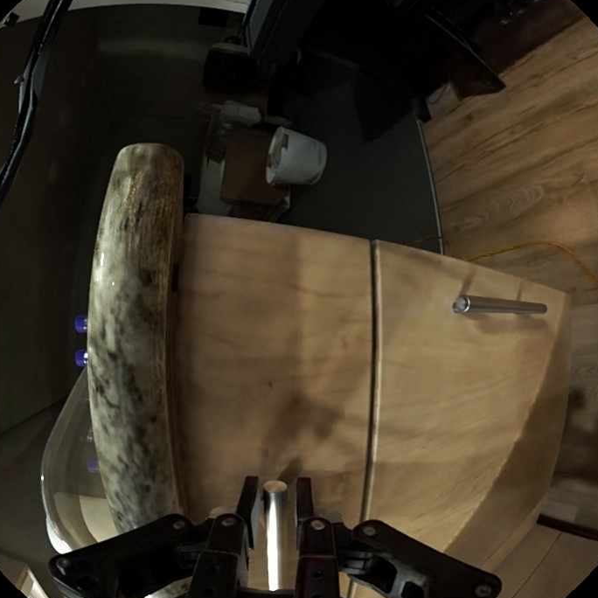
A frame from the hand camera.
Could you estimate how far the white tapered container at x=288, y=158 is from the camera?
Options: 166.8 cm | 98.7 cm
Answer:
166.8 cm
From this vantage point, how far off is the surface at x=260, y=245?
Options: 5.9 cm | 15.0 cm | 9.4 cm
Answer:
15.0 cm
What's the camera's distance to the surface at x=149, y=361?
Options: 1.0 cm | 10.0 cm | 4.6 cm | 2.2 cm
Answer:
10.0 cm
